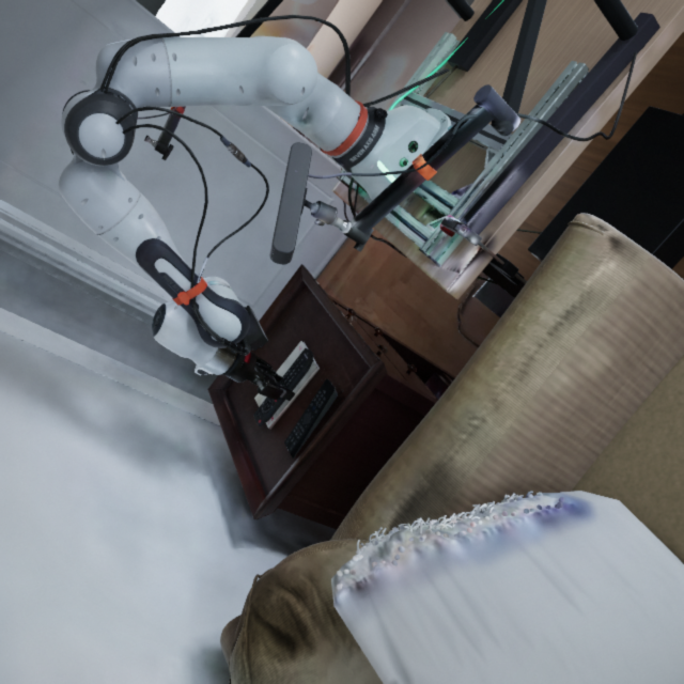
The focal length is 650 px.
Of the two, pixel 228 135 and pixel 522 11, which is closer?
pixel 522 11

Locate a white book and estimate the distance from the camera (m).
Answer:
(274, 420), 1.481 m

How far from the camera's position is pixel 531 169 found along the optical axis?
3.644 feet

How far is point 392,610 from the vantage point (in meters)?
0.76

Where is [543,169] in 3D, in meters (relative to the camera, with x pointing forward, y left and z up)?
(1.119, -0.349, 0.299)

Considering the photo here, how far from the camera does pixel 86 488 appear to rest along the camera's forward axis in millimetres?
1247

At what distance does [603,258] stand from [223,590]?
0.92 metres

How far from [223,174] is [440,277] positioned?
5.285ft

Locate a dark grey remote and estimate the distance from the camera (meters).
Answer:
[324, 394], 1.352 meters

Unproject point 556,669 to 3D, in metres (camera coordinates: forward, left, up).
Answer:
(0.747, -0.248, -0.379)

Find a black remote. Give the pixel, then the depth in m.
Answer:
(292, 373), 1.465 m

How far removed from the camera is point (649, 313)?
937mm

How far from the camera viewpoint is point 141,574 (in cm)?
114.4

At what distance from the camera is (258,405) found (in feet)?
5.17

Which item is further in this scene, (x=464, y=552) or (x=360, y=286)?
(x=360, y=286)

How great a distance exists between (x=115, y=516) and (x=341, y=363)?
544mm

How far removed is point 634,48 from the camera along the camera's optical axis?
106.3 centimetres

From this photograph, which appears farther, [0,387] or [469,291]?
[469,291]

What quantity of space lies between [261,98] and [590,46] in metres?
0.60

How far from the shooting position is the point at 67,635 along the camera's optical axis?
932mm
